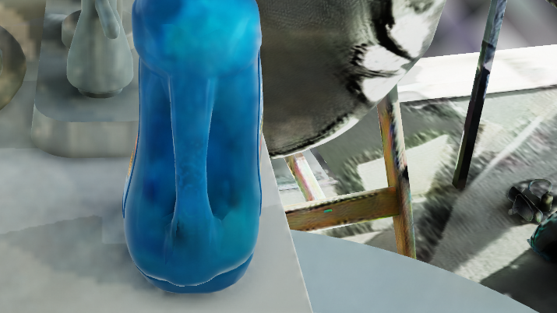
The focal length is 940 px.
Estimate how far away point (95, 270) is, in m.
0.326
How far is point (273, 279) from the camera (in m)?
0.327
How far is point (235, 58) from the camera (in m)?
0.277
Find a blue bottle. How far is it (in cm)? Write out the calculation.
Position in the image: (199, 198)
Edge pixels: (137, 134), (261, 136)
Size in pixels = √((261 − 137)² + (136 − 134)²) = 124 px
Real size ≈ 4.0 cm
Distance from the camera = focal length × real size / size in pixels = 940 × 4.0 / 124 = 30.3 cm
